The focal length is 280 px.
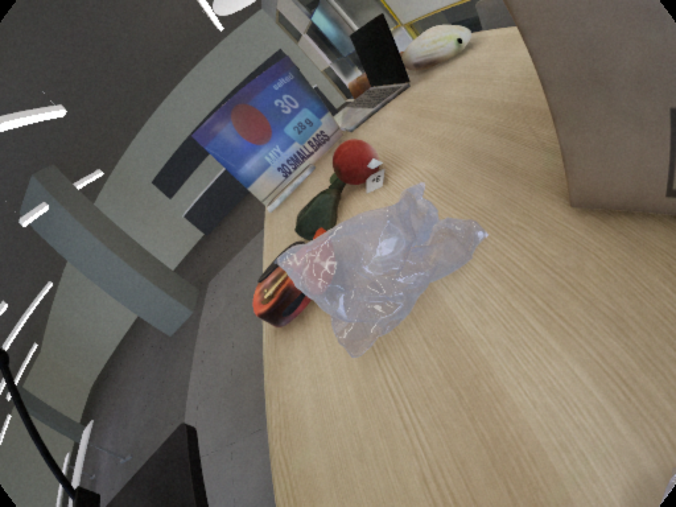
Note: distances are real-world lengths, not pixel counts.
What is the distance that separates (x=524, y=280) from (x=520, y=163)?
0.145 meters

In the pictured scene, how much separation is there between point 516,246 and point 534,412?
0.131m

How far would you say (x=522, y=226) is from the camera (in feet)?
0.672

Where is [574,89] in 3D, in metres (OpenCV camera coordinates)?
(0.141, -0.098, 0.105)

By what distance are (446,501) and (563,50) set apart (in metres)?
0.270

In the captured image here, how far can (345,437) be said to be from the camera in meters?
0.190

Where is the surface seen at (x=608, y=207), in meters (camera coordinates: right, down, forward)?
(0.211, -0.036, 0.147)

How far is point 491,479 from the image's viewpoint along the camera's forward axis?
0.109 m

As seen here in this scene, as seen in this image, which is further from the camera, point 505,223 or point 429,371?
point 505,223

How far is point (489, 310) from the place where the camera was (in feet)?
0.604

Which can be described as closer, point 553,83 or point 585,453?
point 585,453

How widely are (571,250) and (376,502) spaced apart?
228 millimetres

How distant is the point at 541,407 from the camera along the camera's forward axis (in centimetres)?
11.8

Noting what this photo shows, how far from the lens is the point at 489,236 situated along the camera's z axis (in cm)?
22.3

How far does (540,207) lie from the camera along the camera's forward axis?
0.200 m

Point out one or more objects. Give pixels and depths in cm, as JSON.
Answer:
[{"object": "laptop", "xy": [383, 65], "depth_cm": 68.7}, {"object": "plush toy", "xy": [362, 167], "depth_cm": 40.6}]

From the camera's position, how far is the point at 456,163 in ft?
1.044

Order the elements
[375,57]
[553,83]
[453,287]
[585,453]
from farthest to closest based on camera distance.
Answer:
1. [375,57]
2. [453,287]
3. [553,83]
4. [585,453]
